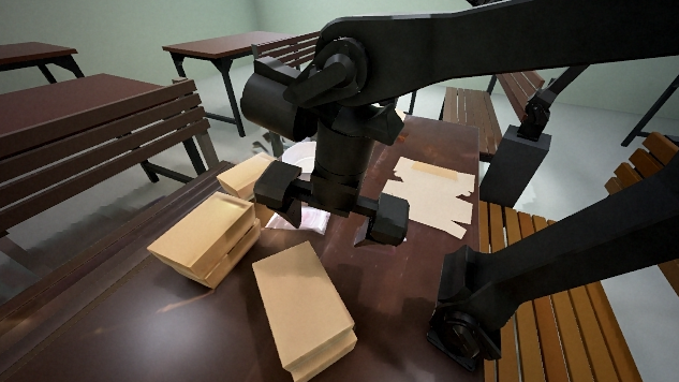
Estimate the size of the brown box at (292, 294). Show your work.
True span ≈ 13.1 cm
Opposite edges: (273, 255), (321, 351)
Apparent span = √((321 − 273)² + (351 − 255)²) = 107 px
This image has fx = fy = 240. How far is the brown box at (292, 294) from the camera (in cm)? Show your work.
Distance = focal length × true span ÷ apparent span = 240 × 13.1 ÷ 107 = 29.4 cm
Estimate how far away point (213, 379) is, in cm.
30.2
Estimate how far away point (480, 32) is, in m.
0.13
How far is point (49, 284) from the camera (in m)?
0.66
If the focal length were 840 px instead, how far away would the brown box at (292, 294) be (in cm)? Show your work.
Distance = focal length × true span ÷ apparent span = 840 × 13.1 ÷ 107 = 102.8 cm
